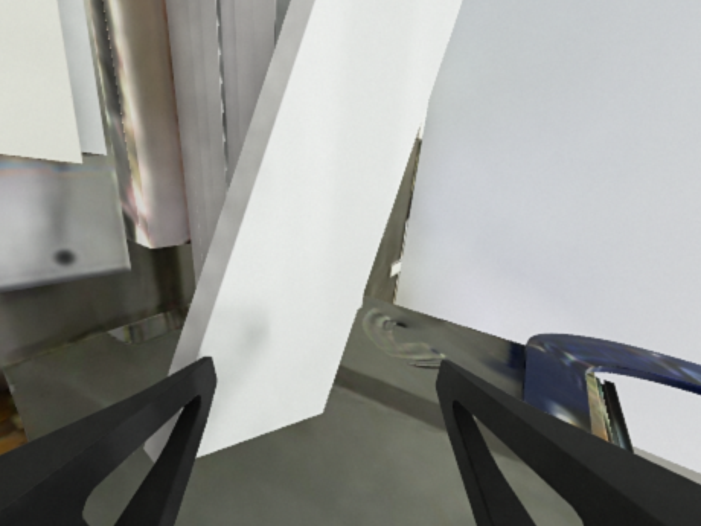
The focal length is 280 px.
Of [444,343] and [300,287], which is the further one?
[444,343]

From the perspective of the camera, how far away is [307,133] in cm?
13.4

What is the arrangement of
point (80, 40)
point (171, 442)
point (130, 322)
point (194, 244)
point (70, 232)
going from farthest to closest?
point (130, 322), point (194, 244), point (70, 232), point (80, 40), point (171, 442)

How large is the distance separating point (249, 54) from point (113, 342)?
571 mm

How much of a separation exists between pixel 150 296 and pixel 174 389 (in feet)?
2.11

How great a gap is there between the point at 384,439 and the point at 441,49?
403 millimetres

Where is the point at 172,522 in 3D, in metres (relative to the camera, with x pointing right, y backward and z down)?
(-0.055, -0.070, 0.080)

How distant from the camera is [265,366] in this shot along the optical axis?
0.14 meters

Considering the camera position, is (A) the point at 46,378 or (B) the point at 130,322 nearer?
(A) the point at 46,378

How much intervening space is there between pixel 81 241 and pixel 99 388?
34.5 cm

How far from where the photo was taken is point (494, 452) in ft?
1.19

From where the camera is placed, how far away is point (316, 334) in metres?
0.18

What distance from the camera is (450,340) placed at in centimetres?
61.7

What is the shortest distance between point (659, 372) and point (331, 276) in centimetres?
69.3

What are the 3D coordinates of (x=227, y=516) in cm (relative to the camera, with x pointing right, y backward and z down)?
(-12.4, -23.4, 25.2)

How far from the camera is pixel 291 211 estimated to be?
135 millimetres

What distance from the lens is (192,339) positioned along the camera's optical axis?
0.11m

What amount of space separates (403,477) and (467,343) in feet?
1.18

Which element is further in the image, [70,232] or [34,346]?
[34,346]

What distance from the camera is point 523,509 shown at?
81mm

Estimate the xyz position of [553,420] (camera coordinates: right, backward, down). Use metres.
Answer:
(0.045, -0.070, 0.038)

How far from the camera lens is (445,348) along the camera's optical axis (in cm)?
58.5

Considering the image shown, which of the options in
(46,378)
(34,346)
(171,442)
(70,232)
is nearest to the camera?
(171,442)
